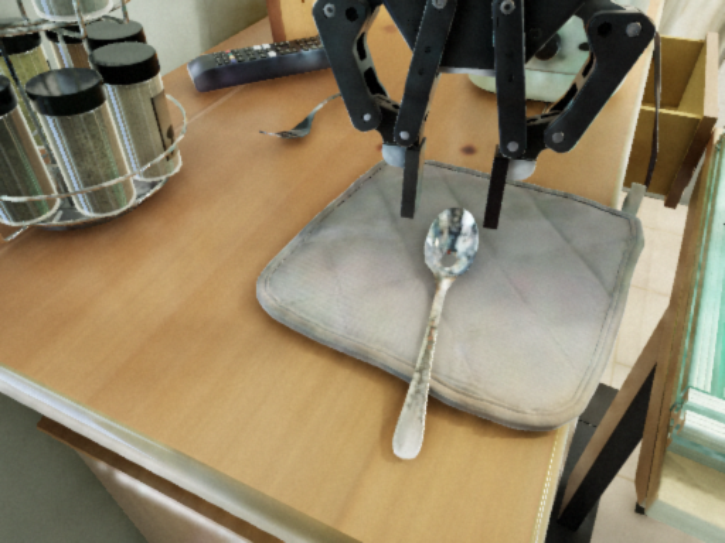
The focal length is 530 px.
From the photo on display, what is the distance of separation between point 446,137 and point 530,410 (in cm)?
29.5

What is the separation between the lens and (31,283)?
36.3 centimetres

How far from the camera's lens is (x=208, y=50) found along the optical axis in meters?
0.662

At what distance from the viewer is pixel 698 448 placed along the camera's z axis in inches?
15.43

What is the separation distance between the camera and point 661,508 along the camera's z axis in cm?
38.2

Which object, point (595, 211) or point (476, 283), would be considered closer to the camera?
point (476, 283)

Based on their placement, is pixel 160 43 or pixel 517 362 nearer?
pixel 517 362

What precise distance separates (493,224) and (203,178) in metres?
0.280

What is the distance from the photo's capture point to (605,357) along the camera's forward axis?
29.4cm

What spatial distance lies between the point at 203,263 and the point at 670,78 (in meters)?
0.988

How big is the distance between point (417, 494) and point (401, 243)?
0.559 ft

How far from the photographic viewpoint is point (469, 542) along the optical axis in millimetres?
235

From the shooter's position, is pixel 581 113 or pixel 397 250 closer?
pixel 581 113

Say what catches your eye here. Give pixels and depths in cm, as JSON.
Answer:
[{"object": "black remote control", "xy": [240, 71], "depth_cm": 56.6}, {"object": "silver spoon", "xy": [456, 234], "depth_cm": 36.2}, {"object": "wire spice rack", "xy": [65, 215], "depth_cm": 40.5}]

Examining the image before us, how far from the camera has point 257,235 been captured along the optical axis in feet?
1.293

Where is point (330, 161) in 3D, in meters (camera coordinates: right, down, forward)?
(-0.028, -0.096, 0.465)

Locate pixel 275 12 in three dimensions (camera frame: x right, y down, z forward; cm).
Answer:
(-10.0, -29.9, 61.3)

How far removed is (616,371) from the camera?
137.3 cm
